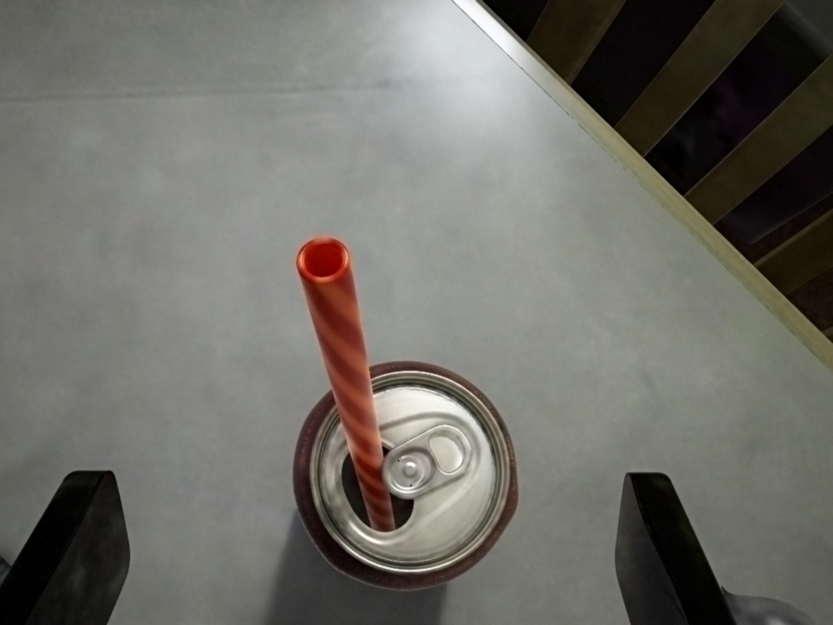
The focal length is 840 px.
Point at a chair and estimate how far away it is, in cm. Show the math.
Pixel: (714, 54)
Opposite edges: (678, 47), (715, 79)
Size in the image = √((715 - 678)² + (79 - 47)²) = 49 px
Actual size ≈ 2.6 cm
Distance from the camera = focal length · actual size / size in the image = 840 · 2.6 / 49 = 44.6 cm
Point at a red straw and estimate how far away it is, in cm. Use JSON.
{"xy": [327, 261], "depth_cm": 13.9}
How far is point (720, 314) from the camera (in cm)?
37.5
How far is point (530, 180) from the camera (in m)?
0.381
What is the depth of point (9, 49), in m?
0.373
